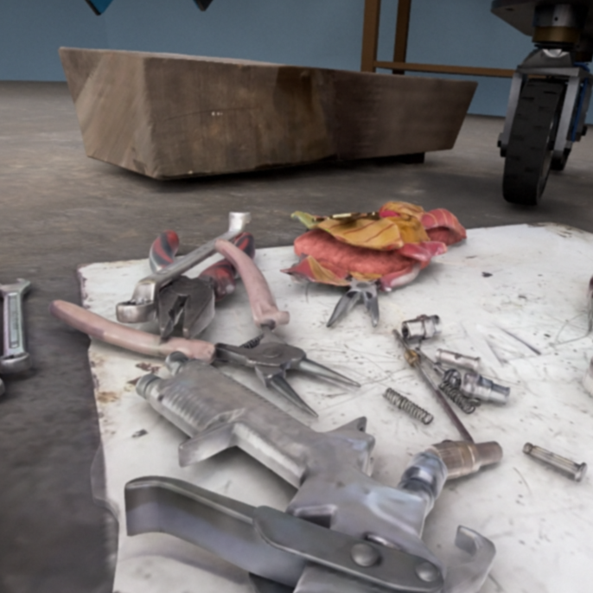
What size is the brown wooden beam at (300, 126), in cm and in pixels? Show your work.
Real span ≈ 66.3 cm
Edge pixels: (75, 109), (456, 139)
Apparent span = √((456 - 75)² + (139 - 109)²) = 382 px
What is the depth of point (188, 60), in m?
0.598
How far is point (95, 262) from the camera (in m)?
0.412
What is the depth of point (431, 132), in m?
0.963
